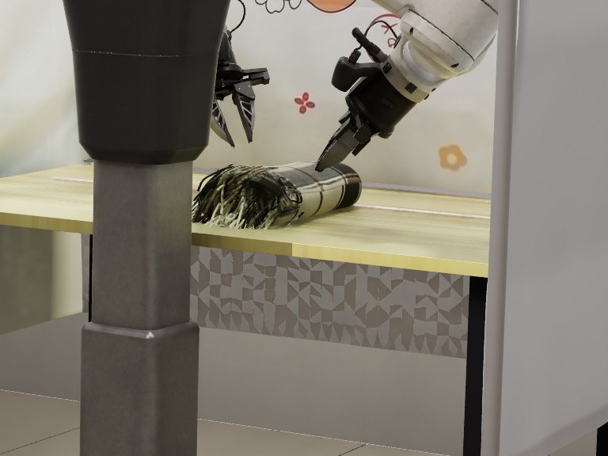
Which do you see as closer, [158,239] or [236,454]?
[158,239]

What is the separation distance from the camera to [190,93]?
3.070 m

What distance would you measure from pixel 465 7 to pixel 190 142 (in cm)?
45.1

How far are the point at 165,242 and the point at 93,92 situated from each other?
0.706 ft

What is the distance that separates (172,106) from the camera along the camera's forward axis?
3.048 metres

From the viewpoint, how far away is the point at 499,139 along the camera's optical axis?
2.763m

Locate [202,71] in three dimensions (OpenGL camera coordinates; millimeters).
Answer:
(-131, 201, -3085)

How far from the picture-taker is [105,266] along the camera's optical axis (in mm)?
3125

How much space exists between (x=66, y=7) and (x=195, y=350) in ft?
1.583

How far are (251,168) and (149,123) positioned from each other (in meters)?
0.320

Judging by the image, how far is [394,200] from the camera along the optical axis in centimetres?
360.2

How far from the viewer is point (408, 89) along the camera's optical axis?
3186mm

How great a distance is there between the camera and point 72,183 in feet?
12.135

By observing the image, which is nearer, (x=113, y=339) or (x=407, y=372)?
(x=113, y=339)

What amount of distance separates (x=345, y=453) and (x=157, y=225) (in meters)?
2.150

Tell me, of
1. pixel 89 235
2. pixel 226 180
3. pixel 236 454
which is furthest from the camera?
pixel 236 454

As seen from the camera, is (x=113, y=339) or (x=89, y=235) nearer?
(x=113, y=339)

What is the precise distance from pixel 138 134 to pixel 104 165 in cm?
8.3

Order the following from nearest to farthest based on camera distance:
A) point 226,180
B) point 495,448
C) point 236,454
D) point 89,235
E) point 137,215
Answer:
point 495,448 < point 137,215 < point 226,180 < point 89,235 < point 236,454

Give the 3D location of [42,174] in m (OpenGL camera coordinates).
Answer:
(-0.414, 0.084, -3.797)

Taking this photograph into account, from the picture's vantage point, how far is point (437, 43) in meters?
2.832

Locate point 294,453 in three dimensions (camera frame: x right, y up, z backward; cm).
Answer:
(-2.1, -48.2, -514.5)

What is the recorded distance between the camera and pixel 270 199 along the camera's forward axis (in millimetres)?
3285
